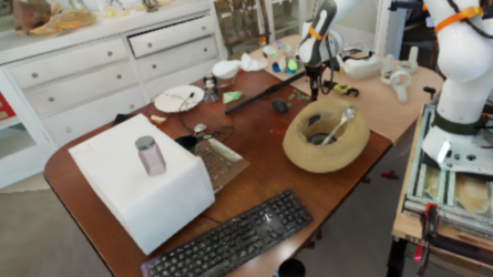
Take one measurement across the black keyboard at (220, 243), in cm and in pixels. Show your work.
Real size ~ 13.5 cm
Edges: (211, 228), (235, 269)
Size in the image = sqrt((235 - 211)**2 + (269 - 228)**2) = 48 px
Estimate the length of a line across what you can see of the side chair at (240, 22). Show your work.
Real size ~ 44.6 cm
Edges: (219, 27), (268, 16)
Size in the image = sqrt((268 - 219)**2 + (27 - 16)**2) = 50 px
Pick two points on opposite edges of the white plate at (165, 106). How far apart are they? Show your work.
Real size ~ 21.6 cm
Edges: (155, 104), (203, 94)
Size in the image = sqrt((203 - 155)**2 + (104 - 94)**2) = 49 px
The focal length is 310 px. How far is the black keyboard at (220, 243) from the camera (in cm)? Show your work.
Depth = focal length * real size / size in the image = 310 * 13.5 / 48 = 87.2 cm
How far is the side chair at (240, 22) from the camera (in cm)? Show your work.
Depth = focal length * real size / size in the image = 310 * 44.6 / 50 = 276.5 cm
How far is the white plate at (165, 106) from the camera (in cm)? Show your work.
Depth = focal length * real size / size in the image = 310 * 21.6 / 49 = 136.7 cm
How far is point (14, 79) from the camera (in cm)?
191.7
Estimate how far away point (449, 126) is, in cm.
85.4
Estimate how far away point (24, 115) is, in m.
2.03
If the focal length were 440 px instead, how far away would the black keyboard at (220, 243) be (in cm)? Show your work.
Depth = focal length * real size / size in the image = 440 * 13.5 / 48 = 123.8 cm
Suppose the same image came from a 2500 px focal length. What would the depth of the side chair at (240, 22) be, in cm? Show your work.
Depth = focal length * real size / size in the image = 2500 * 44.6 / 50 = 2230.0 cm
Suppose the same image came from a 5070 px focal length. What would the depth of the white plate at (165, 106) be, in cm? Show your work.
Depth = focal length * real size / size in the image = 5070 * 21.6 / 49 = 2234.9 cm
